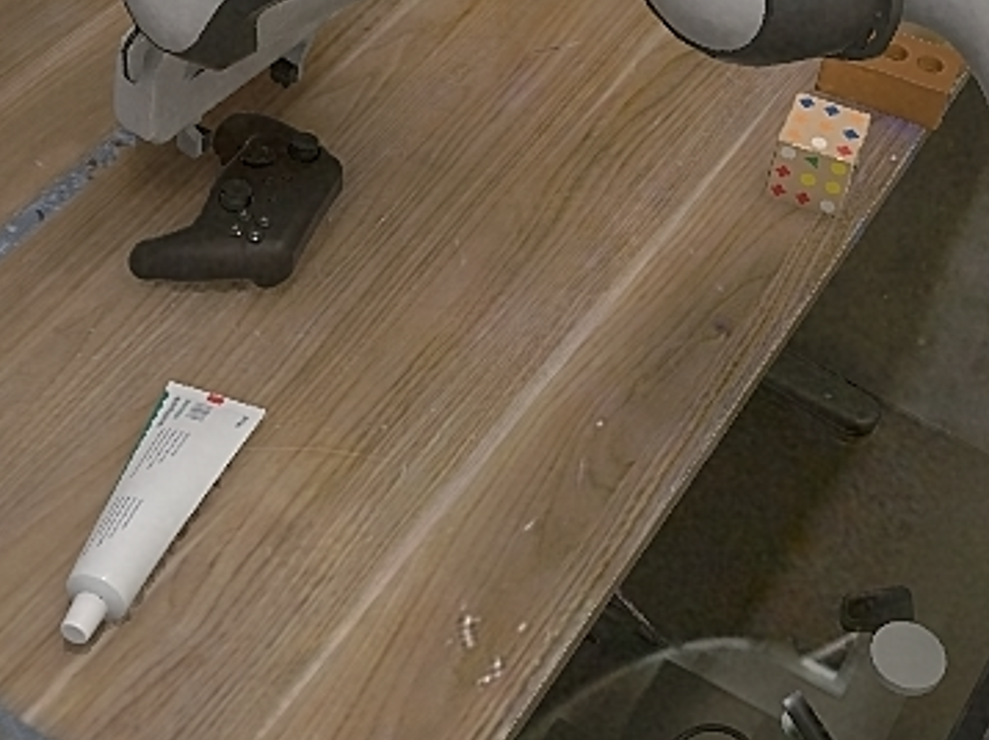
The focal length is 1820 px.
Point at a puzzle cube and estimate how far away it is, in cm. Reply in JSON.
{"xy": [830, 158], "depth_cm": 127.6}
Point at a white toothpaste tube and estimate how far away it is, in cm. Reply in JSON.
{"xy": [156, 468], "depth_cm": 106.3}
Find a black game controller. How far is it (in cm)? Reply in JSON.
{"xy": [252, 189], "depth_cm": 119.6}
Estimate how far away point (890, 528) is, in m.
2.206
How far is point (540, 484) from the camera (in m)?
1.119
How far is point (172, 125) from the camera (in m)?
1.141
